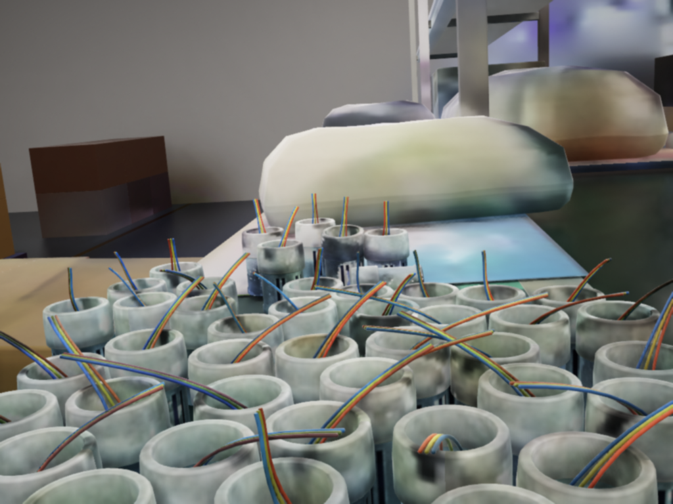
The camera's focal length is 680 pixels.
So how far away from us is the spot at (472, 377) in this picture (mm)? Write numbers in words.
two hundred sixty-three millimetres
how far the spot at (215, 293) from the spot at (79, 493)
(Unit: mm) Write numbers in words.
one hundred eighty-four millimetres
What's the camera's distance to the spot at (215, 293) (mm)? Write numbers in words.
three hundred seventy-one millimetres
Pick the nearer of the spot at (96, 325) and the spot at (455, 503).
the spot at (455, 503)
